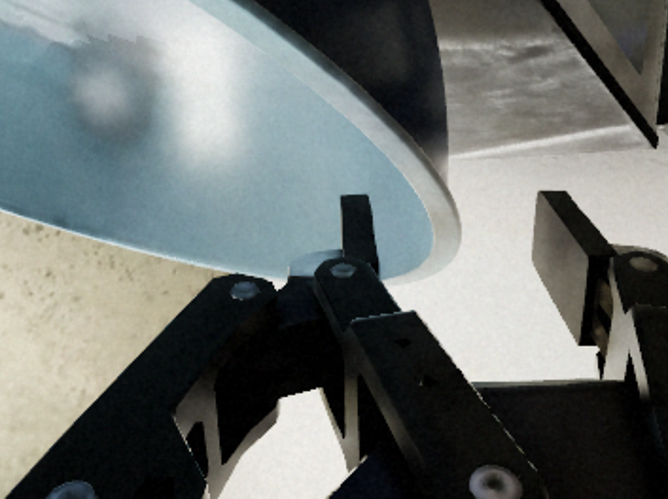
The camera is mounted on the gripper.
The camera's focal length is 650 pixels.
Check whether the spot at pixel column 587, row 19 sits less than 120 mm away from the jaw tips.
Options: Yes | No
No
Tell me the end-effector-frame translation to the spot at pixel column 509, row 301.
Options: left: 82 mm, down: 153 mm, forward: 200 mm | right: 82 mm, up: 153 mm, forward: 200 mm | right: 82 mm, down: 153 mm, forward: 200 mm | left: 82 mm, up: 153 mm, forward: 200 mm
right: 82 mm, down: 153 mm, forward: 200 mm
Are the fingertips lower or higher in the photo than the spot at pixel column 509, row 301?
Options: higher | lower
higher
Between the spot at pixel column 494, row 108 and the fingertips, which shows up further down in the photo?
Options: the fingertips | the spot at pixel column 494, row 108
the fingertips
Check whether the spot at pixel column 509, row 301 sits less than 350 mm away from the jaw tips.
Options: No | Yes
Yes
